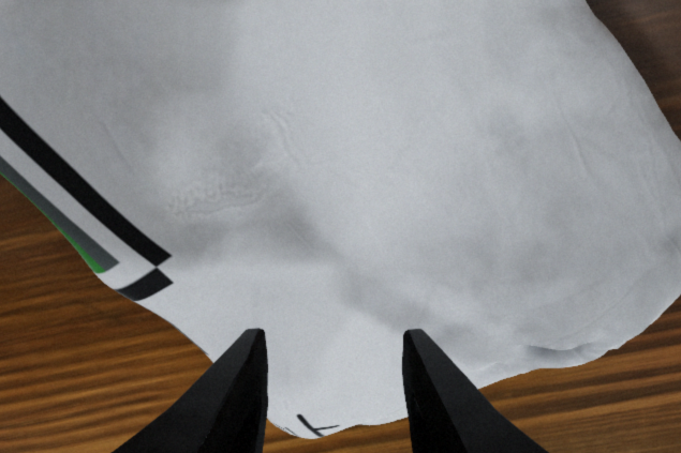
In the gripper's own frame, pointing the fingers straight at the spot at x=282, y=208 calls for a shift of 1.4 centimeters to the left and 2.3 centimeters up.
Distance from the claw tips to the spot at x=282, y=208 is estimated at 3.7 centimeters.
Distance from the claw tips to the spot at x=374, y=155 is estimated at 4.6 centimeters.
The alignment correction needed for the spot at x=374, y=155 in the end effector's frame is 0.9 centimeters to the right and 3.7 centimeters up.
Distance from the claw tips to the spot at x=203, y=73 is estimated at 6.9 centimeters.
